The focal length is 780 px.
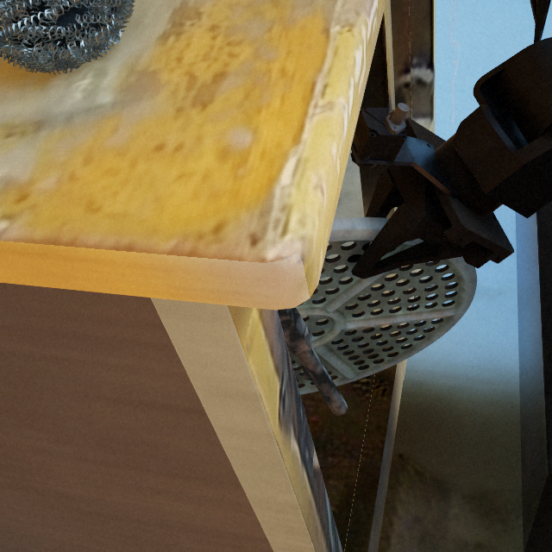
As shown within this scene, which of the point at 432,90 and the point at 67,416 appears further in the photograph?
the point at 432,90

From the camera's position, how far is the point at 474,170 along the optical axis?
483 mm

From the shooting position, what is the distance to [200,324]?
28.5cm

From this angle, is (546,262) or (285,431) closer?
(285,431)

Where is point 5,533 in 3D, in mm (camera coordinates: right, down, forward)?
(-226, 216, 649)

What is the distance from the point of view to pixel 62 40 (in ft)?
0.986

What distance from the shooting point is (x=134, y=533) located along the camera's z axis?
1.831 feet

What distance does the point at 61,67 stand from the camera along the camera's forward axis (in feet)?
1.007

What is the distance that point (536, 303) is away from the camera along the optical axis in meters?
0.758

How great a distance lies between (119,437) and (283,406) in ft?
0.336

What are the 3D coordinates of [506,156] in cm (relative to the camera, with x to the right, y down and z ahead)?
(14.0, -7.2, 47.0)

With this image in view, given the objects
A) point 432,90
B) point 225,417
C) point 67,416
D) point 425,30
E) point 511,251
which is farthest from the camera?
point 432,90

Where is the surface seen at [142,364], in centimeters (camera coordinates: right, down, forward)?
(-5.8, 3.8, 33.6)

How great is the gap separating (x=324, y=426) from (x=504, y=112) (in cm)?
45.7

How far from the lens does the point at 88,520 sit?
21.98 inches

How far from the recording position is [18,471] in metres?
0.501

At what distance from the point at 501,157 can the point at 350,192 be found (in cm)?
60.2

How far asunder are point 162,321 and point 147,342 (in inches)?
1.29

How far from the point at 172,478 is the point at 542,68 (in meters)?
0.327

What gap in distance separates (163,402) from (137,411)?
0.023 m

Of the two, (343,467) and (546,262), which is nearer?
(546,262)

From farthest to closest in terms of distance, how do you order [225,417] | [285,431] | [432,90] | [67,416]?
[432,90] → [67,416] → [285,431] → [225,417]

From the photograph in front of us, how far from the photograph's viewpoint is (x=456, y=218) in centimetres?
48.0
